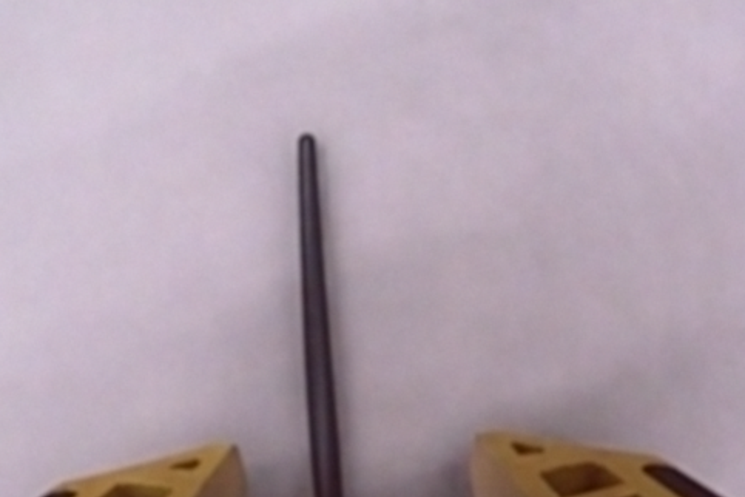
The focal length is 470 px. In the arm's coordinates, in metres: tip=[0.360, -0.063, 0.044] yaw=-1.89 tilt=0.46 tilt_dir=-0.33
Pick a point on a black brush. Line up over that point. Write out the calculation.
Black brush: at (320, 357)
Where the gripper would land: (355, 434)
Gap right in the picture: about -0.006 m
Gap up in the picture: about 0.020 m
Picture right, in the arm's axes = (cos(yaw), sin(yaw)) = (cos(-1.89), sin(-1.89)) = (-0.314, -0.949)
Picture up, in the arm's axes = (-sin(yaw), cos(yaw)) = (0.949, -0.314)
Move = gap right * picture right + gap up * picture up = -0.006 * (-0.314, -0.949) + 0.020 * (0.949, -0.314) = (0.021, -0.001) m
New position = tip + move = (0.360, -0.063) + (0.021, -0.001) = (0.381, -0.064) m
Length of the move = sqrt(0.021^2 + (-0.001)^2) = 0.021 m
Already lined up (within 0.02 m)? 0.021 >= 0.02, so no
